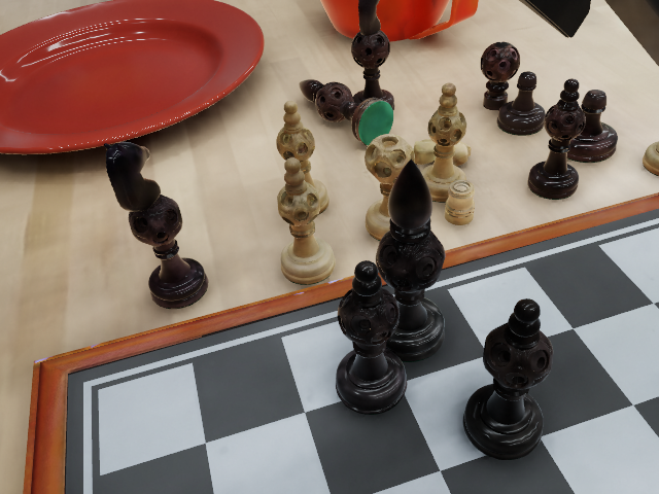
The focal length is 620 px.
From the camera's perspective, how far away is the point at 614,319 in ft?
0.859

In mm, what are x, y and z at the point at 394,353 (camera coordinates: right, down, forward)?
(27, 44, 253)

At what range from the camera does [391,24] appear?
505 mm

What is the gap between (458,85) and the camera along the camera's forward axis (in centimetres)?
46.0

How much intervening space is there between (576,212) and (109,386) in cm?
25.7

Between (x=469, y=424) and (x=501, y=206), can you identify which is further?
(x=501, y=206)

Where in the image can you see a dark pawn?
[370, 378]

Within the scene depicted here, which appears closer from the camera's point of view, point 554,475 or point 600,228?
point 554,475

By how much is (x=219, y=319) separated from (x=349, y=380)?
7.6 centimetres

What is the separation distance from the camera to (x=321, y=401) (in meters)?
0.243

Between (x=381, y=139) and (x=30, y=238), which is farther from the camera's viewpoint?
(x=30, y=238)

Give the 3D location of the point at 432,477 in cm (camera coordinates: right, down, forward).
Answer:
(3.6, 8.1, 21.7)

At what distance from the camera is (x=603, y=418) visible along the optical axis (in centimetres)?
22.8

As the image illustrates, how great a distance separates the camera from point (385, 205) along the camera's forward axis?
1.098ft

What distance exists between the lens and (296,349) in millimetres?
264

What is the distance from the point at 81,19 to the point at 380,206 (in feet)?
1.271

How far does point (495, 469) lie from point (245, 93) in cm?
35.0

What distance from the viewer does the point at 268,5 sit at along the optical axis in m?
0.606

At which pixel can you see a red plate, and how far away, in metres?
[126,53], 0.542 metres
